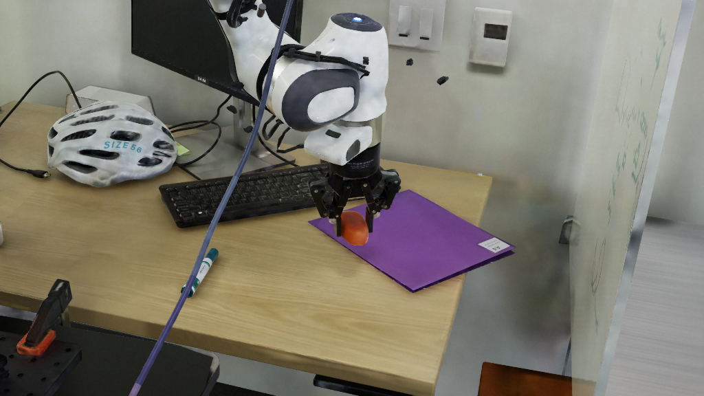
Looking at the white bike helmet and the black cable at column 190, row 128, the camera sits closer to the white bike helmet.
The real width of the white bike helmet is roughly 0.24 meters.
